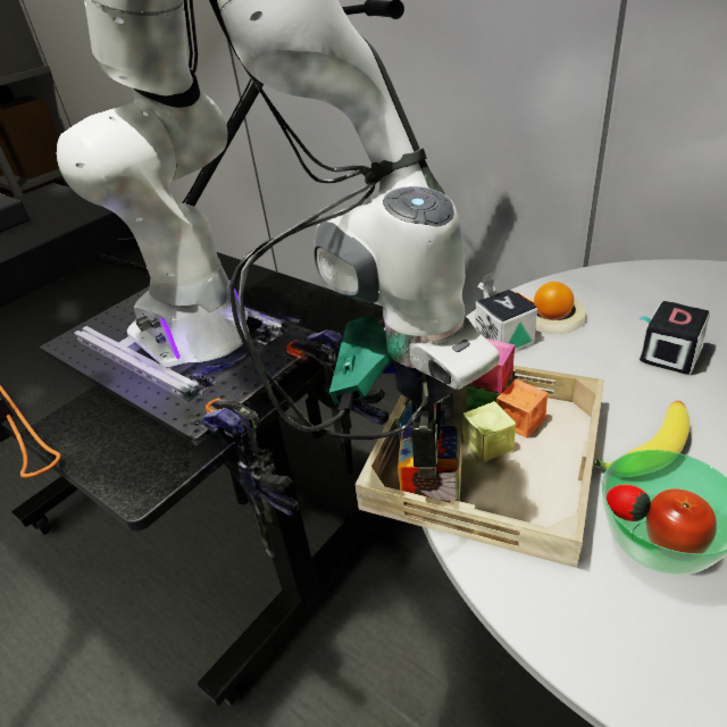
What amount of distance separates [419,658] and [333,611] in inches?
9.43

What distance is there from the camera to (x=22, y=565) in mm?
1687

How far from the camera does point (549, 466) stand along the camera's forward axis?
828 millimetres

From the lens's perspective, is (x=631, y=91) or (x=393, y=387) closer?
(x=631, y=91)

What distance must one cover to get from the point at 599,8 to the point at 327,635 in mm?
1513

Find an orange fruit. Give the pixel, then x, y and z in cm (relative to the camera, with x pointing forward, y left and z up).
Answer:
[557, 293], at (106.1, -34.4, 12.4)

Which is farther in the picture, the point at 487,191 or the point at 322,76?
the point at 487,191

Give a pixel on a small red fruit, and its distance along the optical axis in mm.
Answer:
(631, 501), 685 mm

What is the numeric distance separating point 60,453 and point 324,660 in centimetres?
82.1

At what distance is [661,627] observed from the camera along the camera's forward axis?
0.65 m

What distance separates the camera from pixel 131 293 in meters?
1.27

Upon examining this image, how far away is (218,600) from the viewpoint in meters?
1.54

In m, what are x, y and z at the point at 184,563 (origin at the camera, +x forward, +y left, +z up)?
(1.634, 0.489, -0.548)

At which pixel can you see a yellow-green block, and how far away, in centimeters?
[487,435], 81.4 centimeters

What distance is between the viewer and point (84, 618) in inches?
60.42

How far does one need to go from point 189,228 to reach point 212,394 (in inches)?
10.30

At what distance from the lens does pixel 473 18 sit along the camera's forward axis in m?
1.40

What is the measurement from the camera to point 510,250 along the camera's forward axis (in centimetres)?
168.7

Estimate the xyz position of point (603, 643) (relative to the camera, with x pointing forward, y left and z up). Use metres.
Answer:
(0.637, -0.256, -0.298)

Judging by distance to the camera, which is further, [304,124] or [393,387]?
[393,387]
